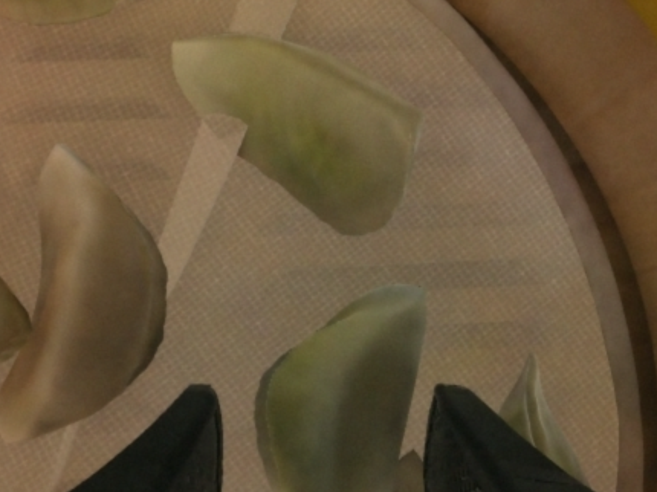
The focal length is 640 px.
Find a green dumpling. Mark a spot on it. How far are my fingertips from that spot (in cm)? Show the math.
Where the fingertips would meet: at (320, 427), depth ≈ 12.0 cm
Green dumpling: at (291, 118), depth ≈ 12.7 cm
Forward = object depth − fingertip depth = 12.7 − 12.0 = 0.7 cm
Right of the fingertips ≈ -0.6 cm
Down from the fingertips ≈ -6.0 cm
Total distance = √(forward² + right² + down²) = √(0.7² + (-0.6)² + (-6.0)²) = 6.1 cm
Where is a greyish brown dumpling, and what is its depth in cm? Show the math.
Position in the image: (67, 347)
Edges: (38, 293), (164, 317)
Apparent size = √((164 − 38)² + (317 − 293)²) = 128 px
True size ≈ 2.5 cm
Distance from the camera = focal length × true size / apparent size = 640 × 2.5 / 128 = 12.5 cm
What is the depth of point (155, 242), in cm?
13.7
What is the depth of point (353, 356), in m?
0.114
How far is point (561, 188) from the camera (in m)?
0.146
